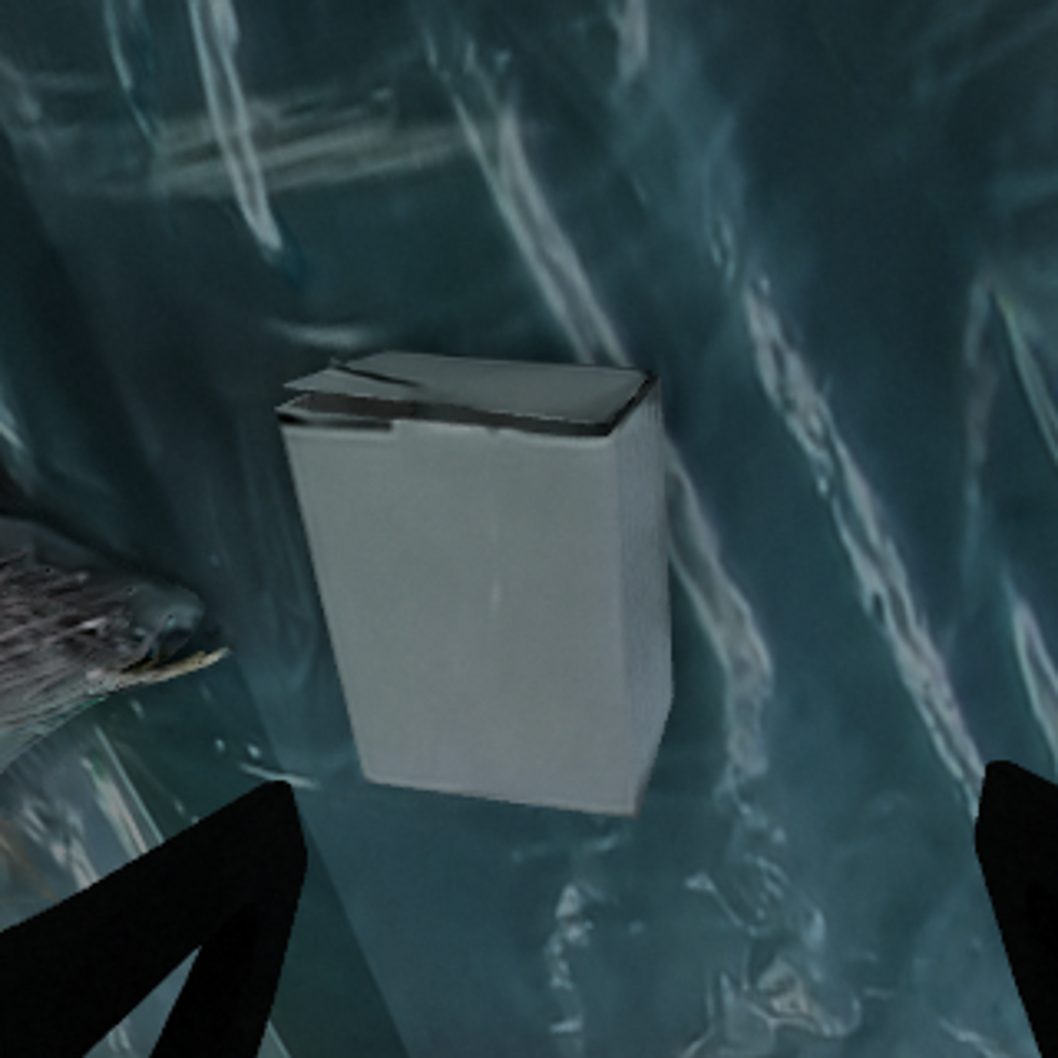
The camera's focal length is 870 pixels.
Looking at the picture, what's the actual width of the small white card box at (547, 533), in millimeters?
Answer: 94 mm
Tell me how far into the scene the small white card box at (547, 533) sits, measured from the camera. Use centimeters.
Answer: 20.7 cm
